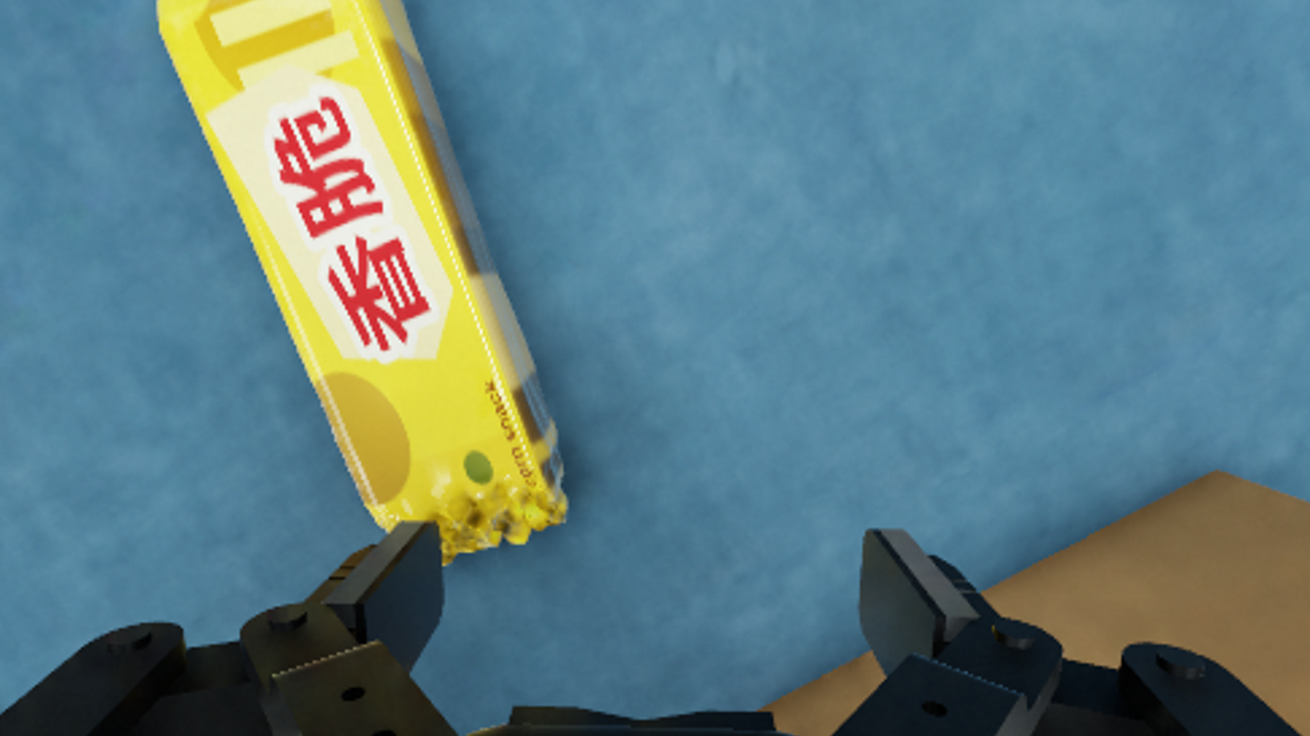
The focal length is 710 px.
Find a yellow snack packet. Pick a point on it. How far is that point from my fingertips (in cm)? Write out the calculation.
Where the fingertips would meet: at (650, 558), depth ≈ 15.1 cm
Yellow snack packet: at (454, 448), depth ≈ 21.5 cm
Ahead = object depth - fingertip depth = 21.5 - 15.1 = 6.4 cm
Right of the fingertips ≈ -5.8 cm
Down from the fingertips ≈ -1.8 cm
Distance = sqrt(ahead^2 + right^2 + down^2) = sqrt(6.4^2 + (-5.8)^2 + (-1.8)^2) = 8.8 cm
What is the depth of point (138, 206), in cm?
23.9
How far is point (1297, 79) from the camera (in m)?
0.239
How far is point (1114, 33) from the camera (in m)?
0.235
